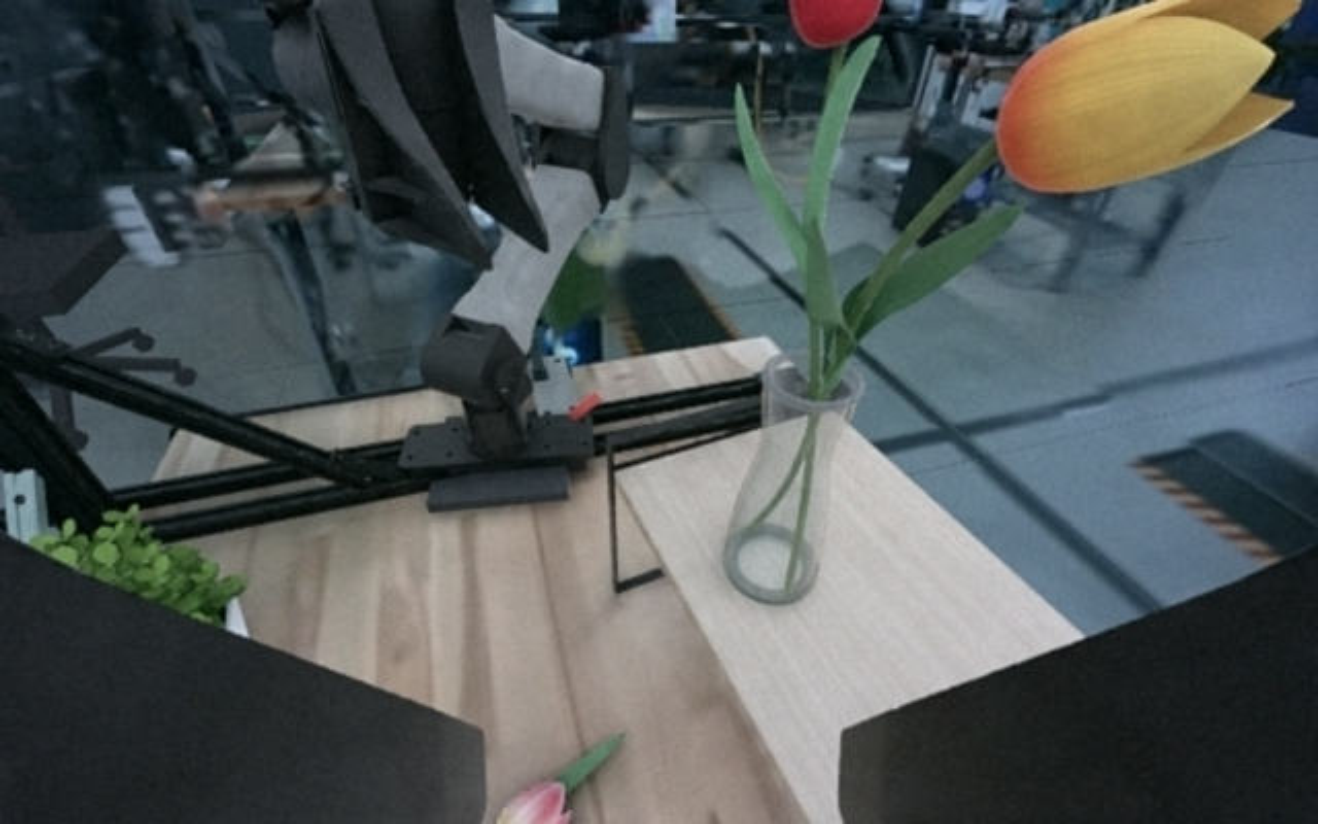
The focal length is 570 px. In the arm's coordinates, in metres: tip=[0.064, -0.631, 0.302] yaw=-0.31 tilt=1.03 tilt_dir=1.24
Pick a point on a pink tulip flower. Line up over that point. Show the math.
Pink tulip flower: at (519, 810)
Spot straight below the gripper: below the image
Error right in the image ≈ -0.077 m
Error up in the image ≈ 0.092 m
Image right, in the arm's axes = (cos(yaw), sin(yaw)) = (cos(-0.31), sin(-0.31)) = (0.952, -0.305)
Image up, in the arm's axes = (-sin(yaw), cos(yaw)) = (0.305, 0.952)
Move = error right * image right + error up * image up = -0.077 * (0.952, -0.305) + 0.092 * (0.305, 0.952) = (-0.045, 0.111) m
Goal = tip + move = (0.064, -0.631) + (-0.045, 0.111) = (0.019, -0.520) m
Length of the move = sqrt((-0.045)^2 + 0.111^2) = 0.120 m
Lined up to begin with (within 0.02 m)? 0.120 >= 0.02, so no
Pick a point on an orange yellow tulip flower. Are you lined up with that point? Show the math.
Orange yellow tulip flower: at (1148, 75)
Spot straight below the gripper: below the image
Error right in the image ≈ 0.086 m
Error up in the image ≈ 0.088 m
Image right, in the arm's axes = (cos(yaw), sin(yaw)) = (cos(-0.31), sin(-0.31)) = (0.952, -0.305)
Image up, in the arm's axes = (-sin(yaw), cos(yaw)) = (0.305, 0.952)
Move = error right * image right + error up * image up = 0.086 * (0.952, -0.305) + 0.088 * (0.305, 0.952) = (0.109, 0.058) m
Goal = tip + move = (0.064, -0.631) + (0.109, 0.058) = (0.173, -0.573) m
Length of the move = sqrt(0.109^2 + 0.058^2) = 0.123 m
Lined up (within 0.02 m)? 0.123 >= 0.02, so no
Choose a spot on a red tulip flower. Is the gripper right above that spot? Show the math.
Red tulip flower: at (820, 21)
Spot straight below the gripper: below the image
Error right in the image ≈ 0.063 m
Error up in the image ≈ 0.243 m
Image right, in the arm's axes = (cos(yaw), sin(yaw)) = (cos(-0.31), sin(-0.31)) = (0.952, -0.305)
Image up, in the arm's axes = (-sin(yaw), cos(yaw)) = (0.305, 0.952)
Move = error right * image right + error up * image up = 0.063 * (0.952, -0.305) + 0.243 * (0.305, 0.952) = (0.134, 0.212) m
Goal = tip + move = (0.064, -0.631) + (0.134, 0.212) = (0.198, -0.419) m
Length of the move = sqrt(0.134^2 + 0.212^2) = 0.251 m
Lined up (within 0.02 m)? 0.251 >= 0.02, so no
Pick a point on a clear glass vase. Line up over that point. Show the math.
Clear glass vase: at (795, 472)
Spot straight below the gripper: below the image
Error right in the image ≈ 0.071 m
Error up in the image ≈ 0.170 m
Image right, in the arm's axes = (cos(yaw), sin(yaw)) = (cos(-0.31), sin(-0.31)) = (0.952, -0.305)
Image up, in the arm's axes = (-sin(yaw), cos(yaw)) = (0.305, 0.952)
Move = error right * image right + error up * image up = 0.071 * (0.952, -0.305) + 0.170 * (0.305, 0.952) = (0.119, 0.140) m
Goal = tip + move = (0.064, -0.631) + (0.119, 0.140) = (0.183, -0.491) m
Length of the move = sqrt(0.119^2 + 0.140^2) = 0.184 m
Lined up to begin with (within 0.02 m)? 0.184 >= 0.02, so no
